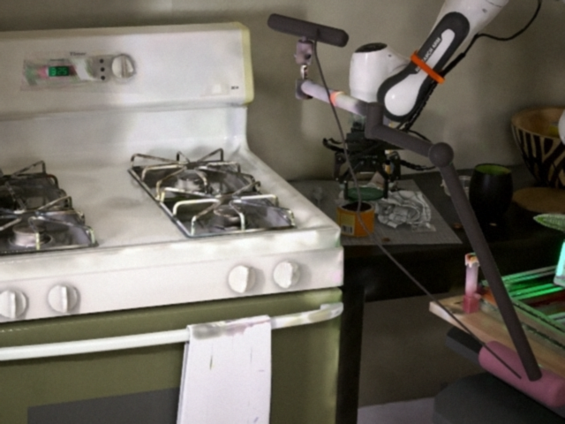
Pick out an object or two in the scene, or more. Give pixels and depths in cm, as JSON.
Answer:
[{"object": "black mug", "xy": [499, 193], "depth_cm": 348.4}, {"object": "checked white towel", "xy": [400, 212], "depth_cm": 344.8}, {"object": "green white brush", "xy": [558, 224], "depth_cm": 343.9}, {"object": "stove knob", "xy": [288, 274], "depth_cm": 284.3}]

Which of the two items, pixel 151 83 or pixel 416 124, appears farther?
pixel 416 124

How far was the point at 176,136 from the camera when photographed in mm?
3322

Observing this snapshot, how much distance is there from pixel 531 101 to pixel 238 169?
3.347 feet

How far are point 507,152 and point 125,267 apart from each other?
146.4 cm

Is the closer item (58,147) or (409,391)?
(58,147)

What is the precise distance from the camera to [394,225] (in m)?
3.42

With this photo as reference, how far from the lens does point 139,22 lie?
11.270 feet

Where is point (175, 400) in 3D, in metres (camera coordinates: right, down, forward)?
(-0.203, 0.357, 2.862)

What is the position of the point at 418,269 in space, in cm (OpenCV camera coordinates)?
(29.9, 12.8, 333.2)

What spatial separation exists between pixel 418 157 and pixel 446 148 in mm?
1286

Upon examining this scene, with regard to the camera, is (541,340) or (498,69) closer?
(541,340)

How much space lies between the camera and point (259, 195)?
2984 millimetres

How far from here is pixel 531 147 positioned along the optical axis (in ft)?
12.08

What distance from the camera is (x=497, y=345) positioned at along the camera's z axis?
2.83 metres

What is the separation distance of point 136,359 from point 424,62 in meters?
0.84

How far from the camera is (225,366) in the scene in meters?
2.81

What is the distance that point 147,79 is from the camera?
322.3 centimetres
